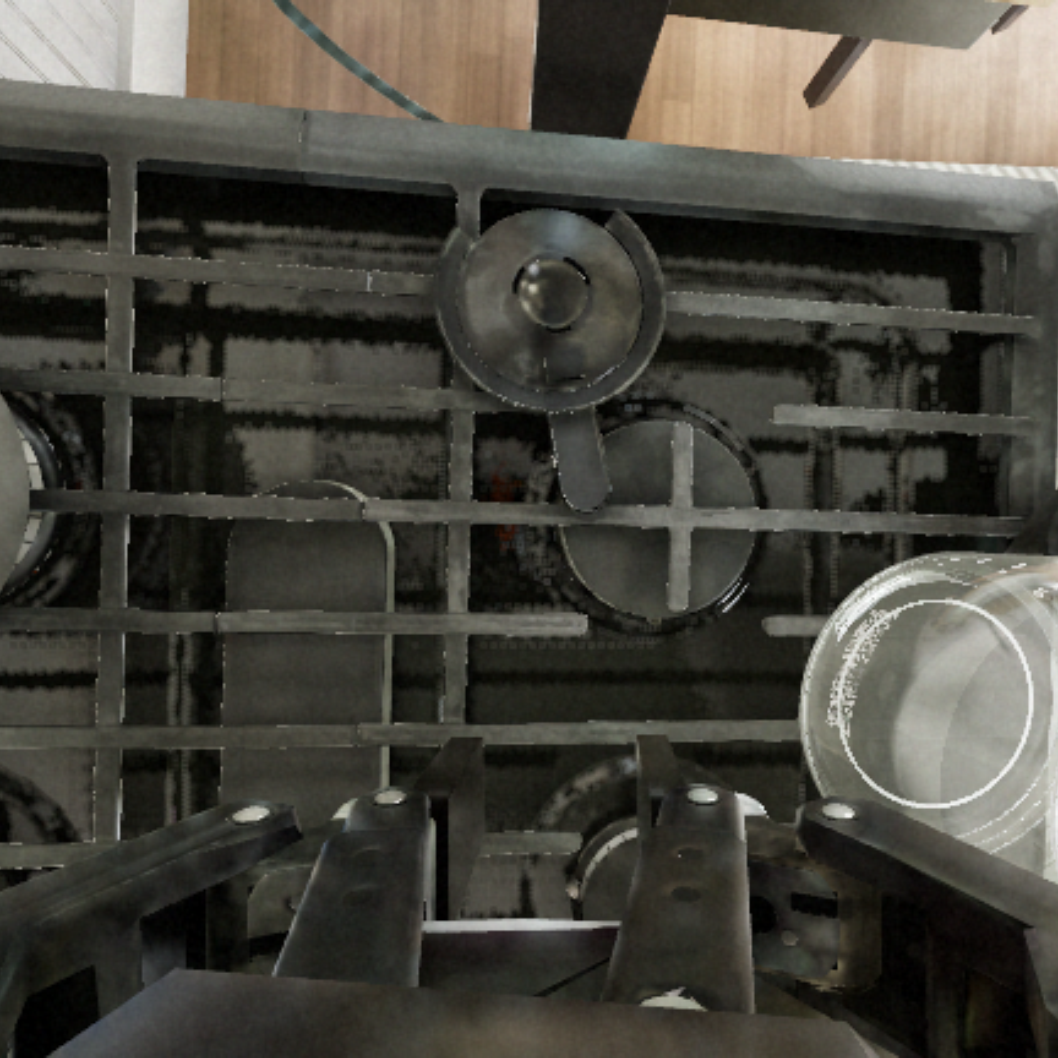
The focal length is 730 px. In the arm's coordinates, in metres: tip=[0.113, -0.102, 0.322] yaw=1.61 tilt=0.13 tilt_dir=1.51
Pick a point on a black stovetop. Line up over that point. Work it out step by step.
Black stovetop: at (55, 123)
Spot straight below the gripper: (522, 625)
Error right in the picture ≈ -0.197 m
Error up in the picture ≈ 0.225 m
Picture right, in the arm's axes = (cos(yaw), sin(yaw)) = (cos(1.61), sin(1.61)) = (-0.039, 0.999)
Picture up, in the arm's axes = (-sin(yaw), cos(yaw)) = (-0.999, -0.039)
Move = error right · picture right + error up · picture up = -0.197 · (-0.039, 0.999) + 0.225 · (-0.999, -0.039) = (-0.217, -0.206) m
New position = tip + move = (0.113, -0.102) + (-0.217, -0.206) = (-0.104, -0.308) m
Length of the move = √((-0.217)² + (-0.206)²) = 0.299 m
Lined up before the move (within 0.02 m)? 0.299 ≥ 0.02, so no
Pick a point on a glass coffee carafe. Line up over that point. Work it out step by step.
Glass coffee carafe: at (1051, 691)
Spot straight below the gripper: (522, 625)
Error right in the picture ≈ 0.161 m
Error up in the picture ≈ 0.002 m
Picture right, in the arm's axes = (cos(yaw), sin(yaw)) = (cos(1.61), sin(1.61)) = (-0.039, 0.999)
Picture up, in the arm's axes = (-sin(yaw), cos(yaw)) = (-0.999, -0.039)
Move = error right · picture right + error up · picture up = 0.161 · (-0.039, 0.999) + 0.002 · (-0.999, -0.039) = (-0.008, 0.161) m
New position = tip + move = (0.113, -0.102) + (-0.008, 0.161) = (0.105, 0.059) m
Length of the move = √((-0.008)² + 0.161²) = 0.161 m
Lined up before the move (within 0.02 m)? 0.161 ≥ 0.02, so no
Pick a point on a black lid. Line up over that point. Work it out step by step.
Black lid: at (554, 297)
Spot straight below the gripper: (522, 625)
Error right in the picture ≈ 0.013 m
Error up in the picture ≈ 0.159 m
Picture right, in the arm's axes = (cos(yaw), sin(yaw)) = (cos(1.61), sin(1.61)) = (-0.039, 0.999)
Picture up, in the arm's axes = (-sin(yaw), cos(yaw)) = (-0.999, -0.039)
Move = error right · picture right + error up · picture up = 0.013 · (-0.039, 0.999) + 0.159 · (-0.999, -0.039) = (-0.159, 0.007) m
New position = tip + move = (0.113, -0.102) + (-0.159, 0.007) = (-0.046, -0.095) m
Length of the move = √((-0.159)² + 0.007²) = 0.159 m
Lined up before the move (within 0.02 m)? 0.159 ≥ 0.02, so no
